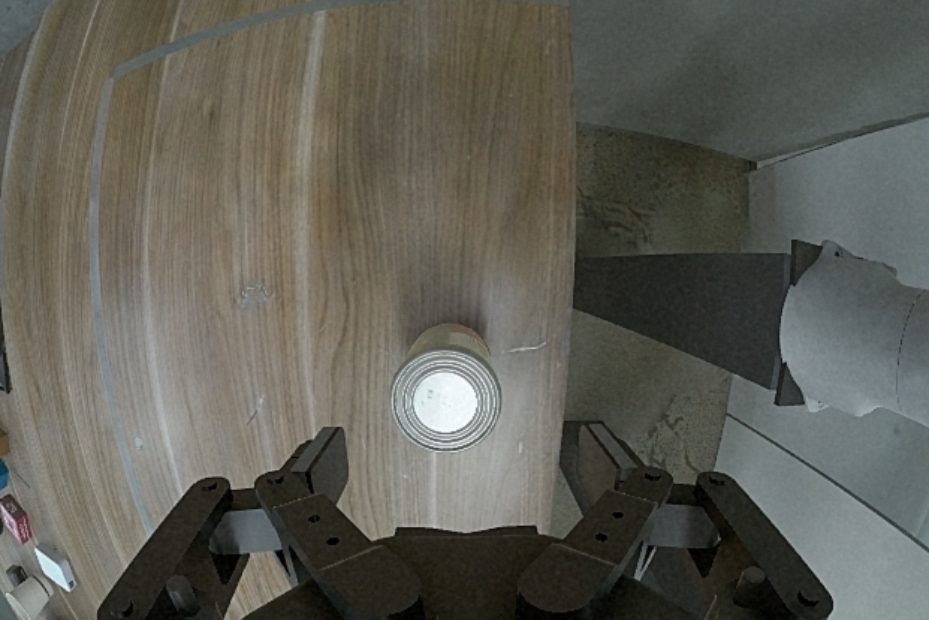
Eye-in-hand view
- gripper advance to level with the soup can (m): 0.080
- the soup can L/R of the fingertips: left
- the point at [494, 379] gripper-relative location (m): 0.019 right / 0.003 up / 0.079 forward
- shift to point the jaws at the point at [563, 36] (m): 0.088 right / 0.273 up
